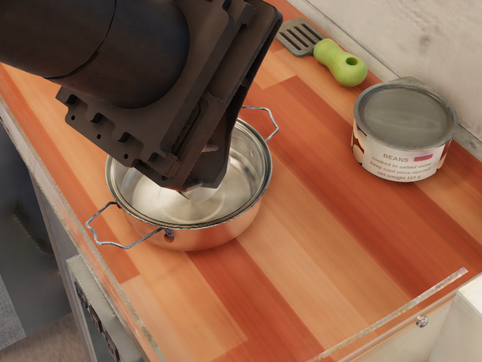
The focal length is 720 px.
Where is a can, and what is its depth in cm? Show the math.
Location: (363, 145)
Edges: (351, 144), (441, 164)
Span in the image = √((441 - 351)² + (164 - 144)²) = 92 px
Physical span ≈ 5.7 cm
Distance = focal length · physical span / span in the image = 720 · 5.7 / 92 = 44.6 cm
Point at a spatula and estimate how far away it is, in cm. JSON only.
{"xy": [346, 69], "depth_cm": 50.3}
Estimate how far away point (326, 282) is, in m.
0.41
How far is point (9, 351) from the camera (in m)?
0.97
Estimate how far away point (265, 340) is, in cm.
38.2
